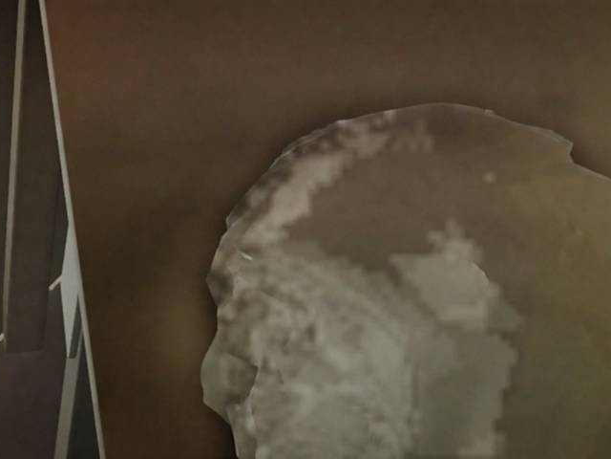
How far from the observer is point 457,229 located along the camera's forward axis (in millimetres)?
467

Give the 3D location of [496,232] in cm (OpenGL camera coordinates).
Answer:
(5.4, -0.1, -46.8)

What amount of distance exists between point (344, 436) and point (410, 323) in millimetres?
35

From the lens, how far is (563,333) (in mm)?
450

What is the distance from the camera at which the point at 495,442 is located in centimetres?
43.4

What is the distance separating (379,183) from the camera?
48.3 cm

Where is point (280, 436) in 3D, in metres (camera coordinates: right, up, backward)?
(-0.007, -0.056, -0.447)

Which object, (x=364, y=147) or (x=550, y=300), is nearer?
(x=550, y=300)

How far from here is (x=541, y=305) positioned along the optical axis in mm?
454

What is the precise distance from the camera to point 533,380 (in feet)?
1.449

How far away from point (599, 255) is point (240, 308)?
0.105m

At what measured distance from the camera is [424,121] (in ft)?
1.682

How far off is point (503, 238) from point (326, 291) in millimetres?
53

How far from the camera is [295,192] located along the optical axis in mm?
486

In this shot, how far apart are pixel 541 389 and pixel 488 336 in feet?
0.066

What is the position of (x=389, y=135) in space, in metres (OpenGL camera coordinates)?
(0.026, 0.029, -0.505)

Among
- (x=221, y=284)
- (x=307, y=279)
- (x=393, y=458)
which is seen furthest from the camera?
(x=221, y=284)

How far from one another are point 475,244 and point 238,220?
77 millimetres

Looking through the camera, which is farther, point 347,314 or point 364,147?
point 364,147

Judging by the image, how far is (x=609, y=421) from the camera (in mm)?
445

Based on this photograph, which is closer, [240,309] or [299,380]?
[299,380]

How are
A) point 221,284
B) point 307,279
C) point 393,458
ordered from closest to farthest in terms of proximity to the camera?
point 393,458, point 307,279, point 221,284

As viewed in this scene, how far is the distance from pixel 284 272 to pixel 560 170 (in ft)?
0.322
